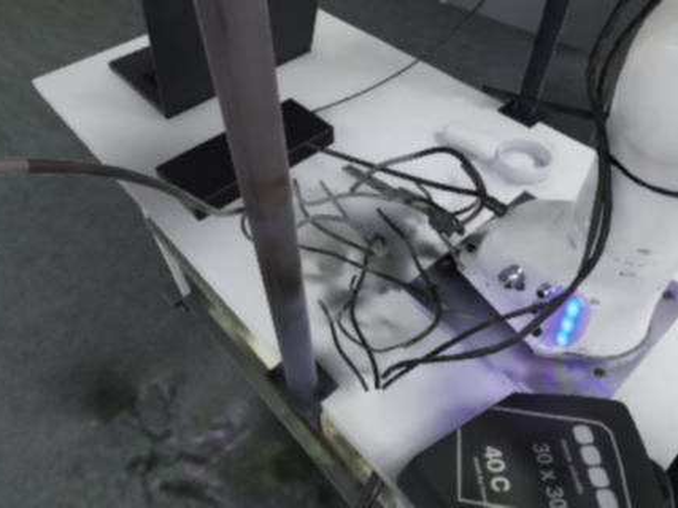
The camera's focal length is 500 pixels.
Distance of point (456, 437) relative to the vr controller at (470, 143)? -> 49.2 centimetres
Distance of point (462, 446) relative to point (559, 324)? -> 17.9 centimetres
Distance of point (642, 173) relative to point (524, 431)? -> 24.8 centimetres
